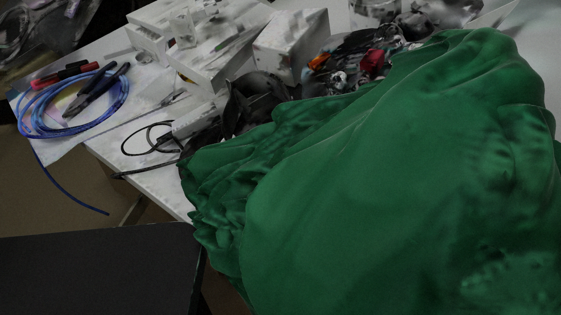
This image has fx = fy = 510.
Please tell me the depth of the pliers seen at (83, 98) as seen from the camera. Give it in centimeters.
103.7 centimetres.
Is the camera closer to the charger seen at (204, 120) than to the spot at pixel (495, 255)? Return a boolean.
False
If I'm looking through this camera, how far away is the spot at pixel (92, 309), in centimeters?
63.4 centimetres.
What's the 3D distance the charger seen at (204, 120) to the pliers seen at (83, 98), in centimeters?
29.9 centimetres.
depth from camera for the spot at pixel (343, 287)
Give it in centimeters.
50.6 centimetres.
Tell me how far it is between the spot at pixel (92, 309) and the spot at pixel (69, 290). Give it in centimeters.
5.3 centimetres.
Estimate the real-world distance between the spot at pixel (45, 281) and the spot at pixel (495, 255). Give it in centimeters.
56.1 centimetres.
